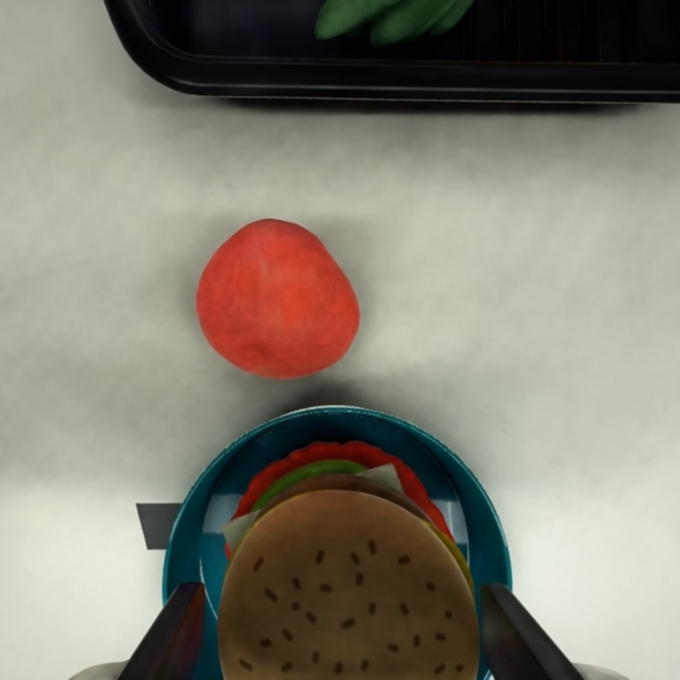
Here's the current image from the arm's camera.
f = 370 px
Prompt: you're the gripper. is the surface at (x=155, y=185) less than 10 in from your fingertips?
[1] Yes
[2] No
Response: [1]

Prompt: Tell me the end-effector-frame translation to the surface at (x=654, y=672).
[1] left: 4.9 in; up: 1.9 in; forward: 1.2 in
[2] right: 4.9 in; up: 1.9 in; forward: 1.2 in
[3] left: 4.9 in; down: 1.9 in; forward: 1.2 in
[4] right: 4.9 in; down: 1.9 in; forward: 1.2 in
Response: [4]

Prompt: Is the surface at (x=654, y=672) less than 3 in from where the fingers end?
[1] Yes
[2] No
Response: [2]

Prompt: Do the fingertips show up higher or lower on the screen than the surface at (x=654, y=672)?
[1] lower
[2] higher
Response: [2]

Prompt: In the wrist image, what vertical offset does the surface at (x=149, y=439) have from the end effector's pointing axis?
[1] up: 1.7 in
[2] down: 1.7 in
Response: [1]

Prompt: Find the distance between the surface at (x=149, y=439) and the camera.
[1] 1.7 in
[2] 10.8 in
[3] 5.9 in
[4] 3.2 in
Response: [3]

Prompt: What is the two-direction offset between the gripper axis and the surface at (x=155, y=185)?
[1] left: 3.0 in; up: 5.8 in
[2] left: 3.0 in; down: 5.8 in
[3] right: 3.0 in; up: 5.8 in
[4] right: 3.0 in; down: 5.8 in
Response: [1]

